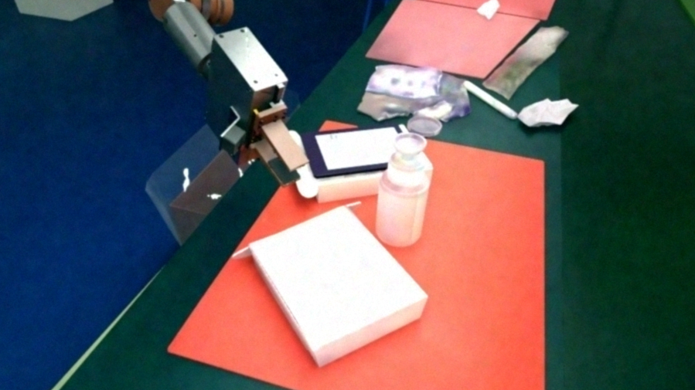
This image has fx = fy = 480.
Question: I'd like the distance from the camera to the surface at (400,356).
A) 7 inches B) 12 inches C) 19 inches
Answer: C

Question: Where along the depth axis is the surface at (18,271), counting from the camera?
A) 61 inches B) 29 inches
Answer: A

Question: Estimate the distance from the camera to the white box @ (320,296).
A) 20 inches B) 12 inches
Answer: A

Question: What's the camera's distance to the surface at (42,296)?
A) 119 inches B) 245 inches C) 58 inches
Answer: C

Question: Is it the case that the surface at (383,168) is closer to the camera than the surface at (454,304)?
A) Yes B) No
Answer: B

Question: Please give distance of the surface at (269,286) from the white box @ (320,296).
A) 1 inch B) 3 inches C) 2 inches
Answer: B

